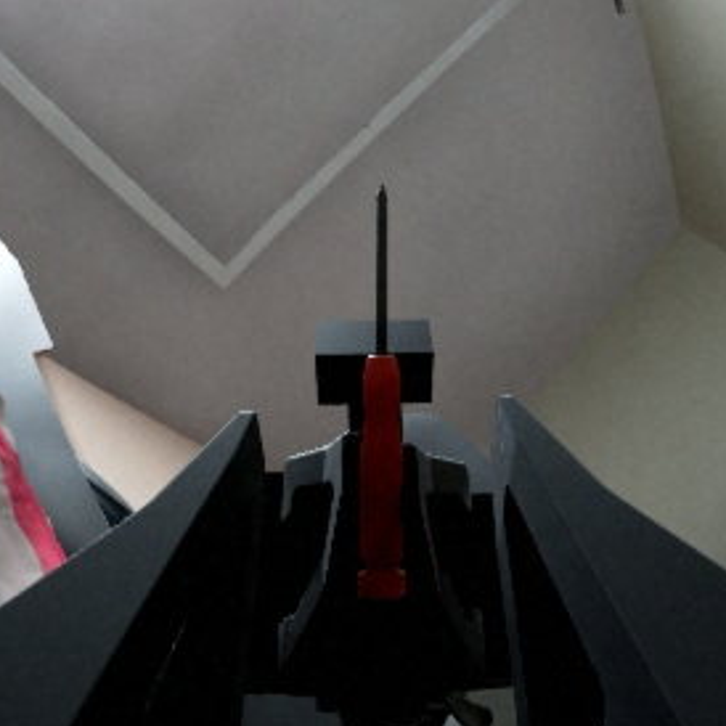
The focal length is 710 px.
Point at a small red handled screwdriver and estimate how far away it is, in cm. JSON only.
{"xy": [388, 494], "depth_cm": 12.7}
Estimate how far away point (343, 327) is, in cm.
26.6
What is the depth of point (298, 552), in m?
0.188
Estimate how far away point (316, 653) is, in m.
0.156
